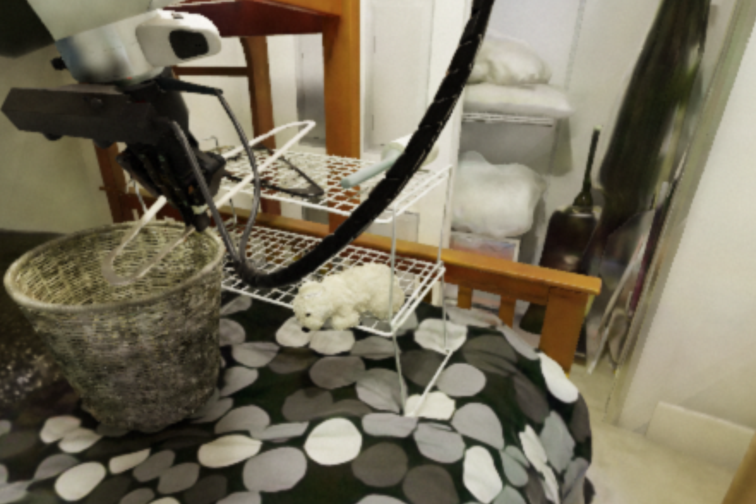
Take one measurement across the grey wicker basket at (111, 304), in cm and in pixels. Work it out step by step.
True span ≈ 33.0 cm
Edges: (107, 425), (115, 222)
Apparent span = √((115 - 107)² + (425 - 222)²) = 203 px
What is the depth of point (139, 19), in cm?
34.9
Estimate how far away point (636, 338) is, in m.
1.607
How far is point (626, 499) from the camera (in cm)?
146.1
